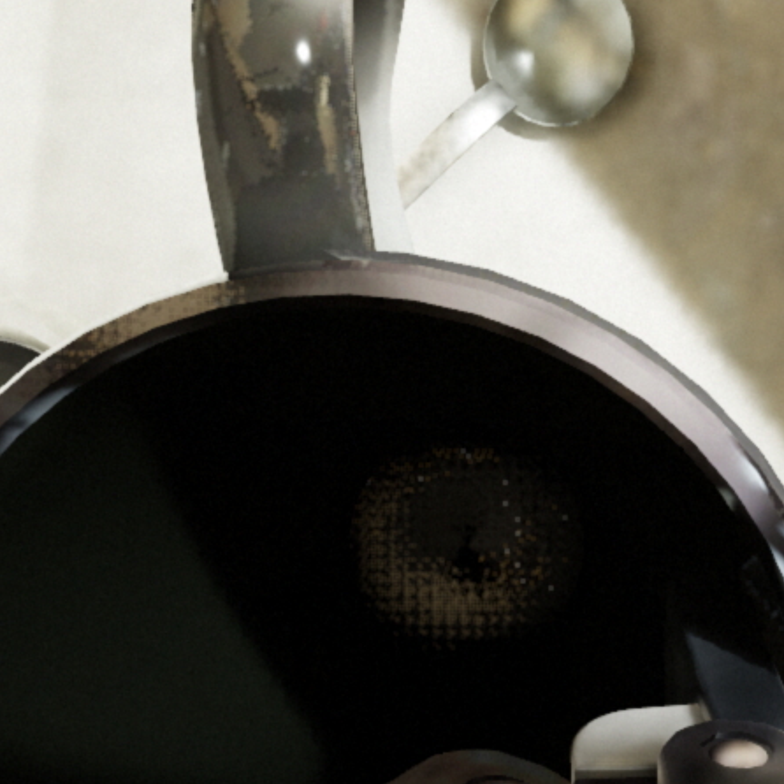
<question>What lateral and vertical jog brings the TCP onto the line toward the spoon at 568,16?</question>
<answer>left by 1 mm, up by 52 mm</answer>
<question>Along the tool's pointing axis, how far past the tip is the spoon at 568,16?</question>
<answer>286 mm</answer>
